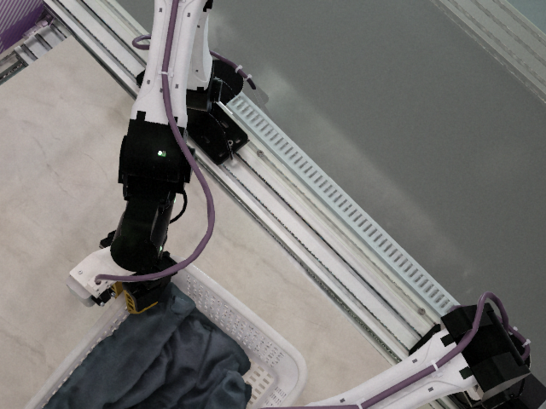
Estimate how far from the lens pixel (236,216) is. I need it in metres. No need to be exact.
About 1.6 metres.
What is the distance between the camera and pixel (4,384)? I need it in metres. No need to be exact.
About 1.5 metres.
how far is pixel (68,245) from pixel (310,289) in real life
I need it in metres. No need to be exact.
About 0.4 metres.
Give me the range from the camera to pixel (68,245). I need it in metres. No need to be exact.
About 1.6 metres.
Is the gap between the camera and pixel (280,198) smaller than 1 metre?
Nope.
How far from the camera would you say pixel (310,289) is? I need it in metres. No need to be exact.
About 1.6 metres.
